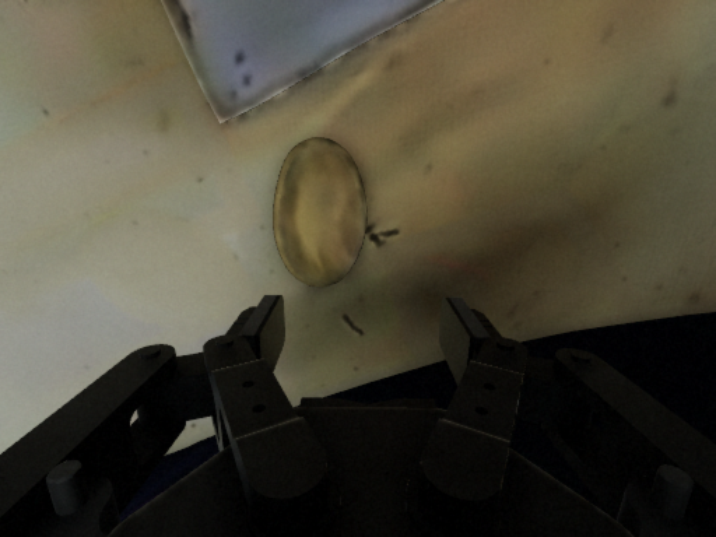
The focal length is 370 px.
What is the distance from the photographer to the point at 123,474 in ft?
0.273

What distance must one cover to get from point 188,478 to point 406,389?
176 mm

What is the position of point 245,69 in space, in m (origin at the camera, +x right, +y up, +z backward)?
(-0.051, 0.091, -0.171)

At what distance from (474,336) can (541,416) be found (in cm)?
2.8

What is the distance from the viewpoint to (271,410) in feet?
0.239

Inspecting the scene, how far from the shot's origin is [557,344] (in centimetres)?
21.5

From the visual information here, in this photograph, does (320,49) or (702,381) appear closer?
(320,49)

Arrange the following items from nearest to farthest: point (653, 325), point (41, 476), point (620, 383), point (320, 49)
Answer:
point (41, 476) → point (620, 383) → point (320, 49) → point (653, 325)

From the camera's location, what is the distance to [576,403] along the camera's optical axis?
3.94 inches

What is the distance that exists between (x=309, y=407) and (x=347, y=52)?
0.504 ft

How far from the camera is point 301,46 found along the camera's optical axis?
0.168 metres

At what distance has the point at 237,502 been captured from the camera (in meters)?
0.060

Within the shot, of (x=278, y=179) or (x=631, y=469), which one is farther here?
(x=278, y=179)

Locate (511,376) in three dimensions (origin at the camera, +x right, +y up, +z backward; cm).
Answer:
(3.5, -2.4, -8.5)

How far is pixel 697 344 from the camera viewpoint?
214 millimetres

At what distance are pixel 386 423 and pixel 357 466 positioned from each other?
13mm

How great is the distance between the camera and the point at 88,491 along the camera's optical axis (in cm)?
6.9
